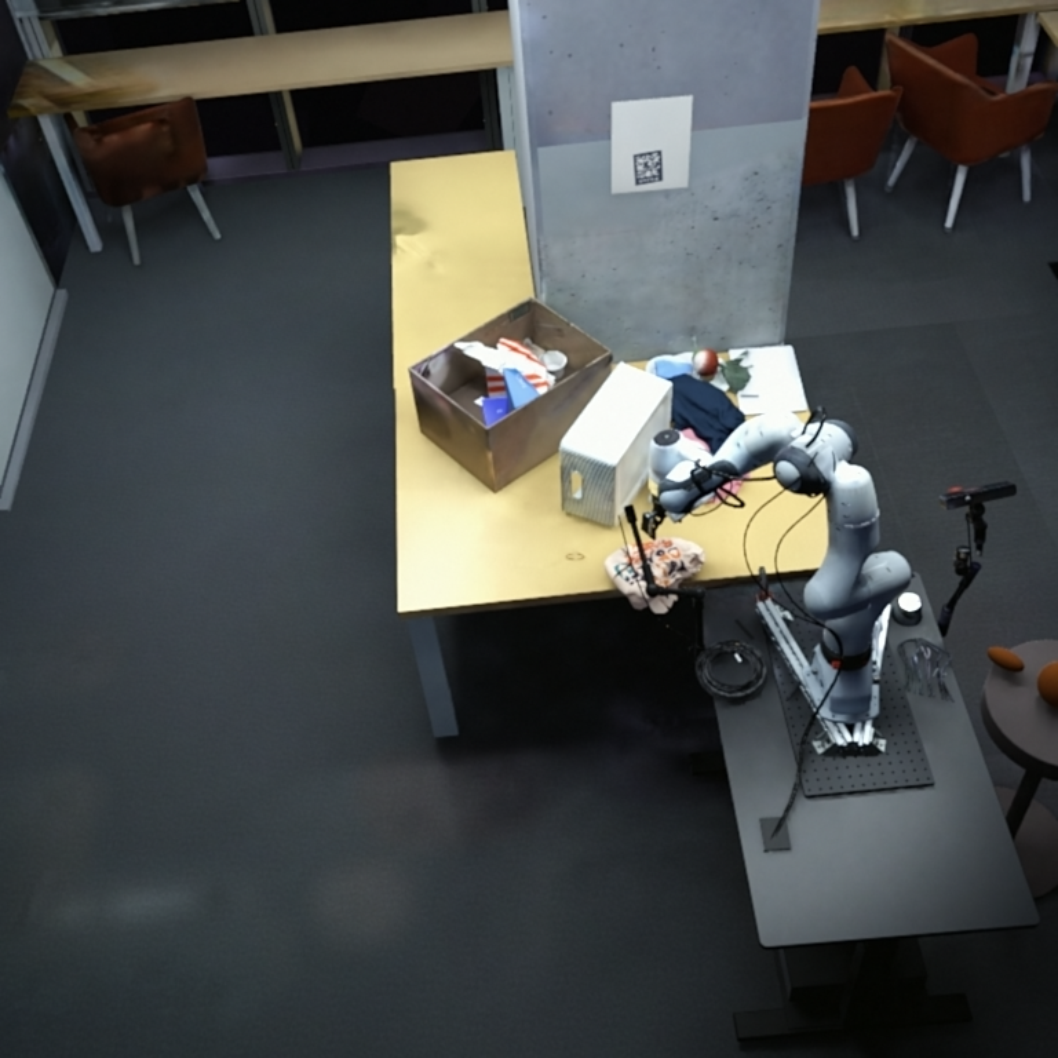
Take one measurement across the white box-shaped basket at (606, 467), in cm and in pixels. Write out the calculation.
Actual span ≈ 44.5 cm
Edge pixels: (581, 516), (641, 371)
Span in pixels = √((641 - 581)² + (516 - 371)²) = 157 px
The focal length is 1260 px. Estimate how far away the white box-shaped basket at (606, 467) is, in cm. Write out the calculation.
Distance = focal length × actual span / span in pixels = 1260 × 44.5 / 157 = 357.1 cm
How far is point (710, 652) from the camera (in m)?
3.228
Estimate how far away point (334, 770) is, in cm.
395.3
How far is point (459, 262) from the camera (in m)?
4.436
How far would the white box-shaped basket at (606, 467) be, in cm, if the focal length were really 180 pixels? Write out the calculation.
Distance = focal length × actual span / span in pixels = 180 × 44.5 / 157 = 51.0 cm
